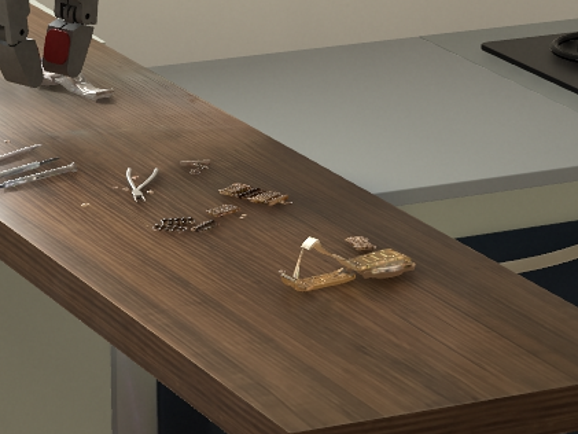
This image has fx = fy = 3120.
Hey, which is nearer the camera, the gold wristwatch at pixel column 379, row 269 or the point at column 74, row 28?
the gold wristwatch at pixel column 379, row 269
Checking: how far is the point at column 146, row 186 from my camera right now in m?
approximately 2.67 metres
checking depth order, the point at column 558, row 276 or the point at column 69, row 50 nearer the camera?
the point at column 69, row 50
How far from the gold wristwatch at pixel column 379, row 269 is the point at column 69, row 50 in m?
approximately 0.56 metres
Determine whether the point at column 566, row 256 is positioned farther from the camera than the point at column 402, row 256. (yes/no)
yes
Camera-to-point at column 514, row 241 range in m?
approximately 3.61 metres
